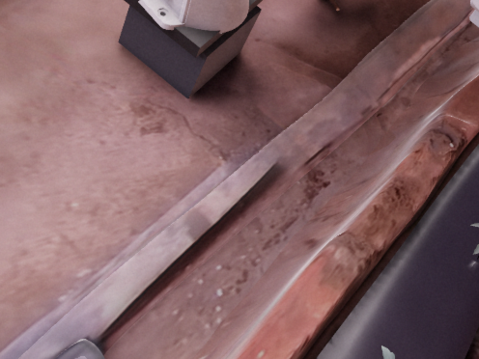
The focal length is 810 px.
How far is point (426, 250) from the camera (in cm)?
105.1
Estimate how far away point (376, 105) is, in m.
1.319
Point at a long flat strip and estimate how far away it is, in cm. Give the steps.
Position in the image: (309, 143)
Endpoints: (261, 149), (293, 184)
Size in the image = √((293 - 261)² + (184 - 149)²) = 47 px
Physical size ≈ 6.9 cm
Distance = focal length · physical size / size in the image = 810 · 6.9 / 47 = 118.9 cm
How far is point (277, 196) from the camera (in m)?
1.150
